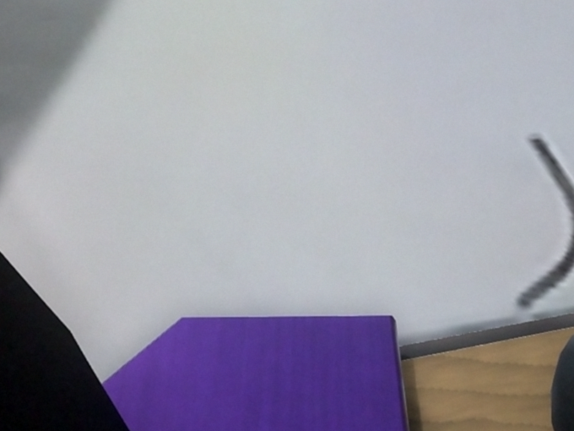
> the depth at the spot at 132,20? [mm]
199mm
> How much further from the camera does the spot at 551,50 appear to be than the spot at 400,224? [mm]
44mm
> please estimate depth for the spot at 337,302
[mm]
129mm
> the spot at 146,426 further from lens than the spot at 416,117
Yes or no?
no
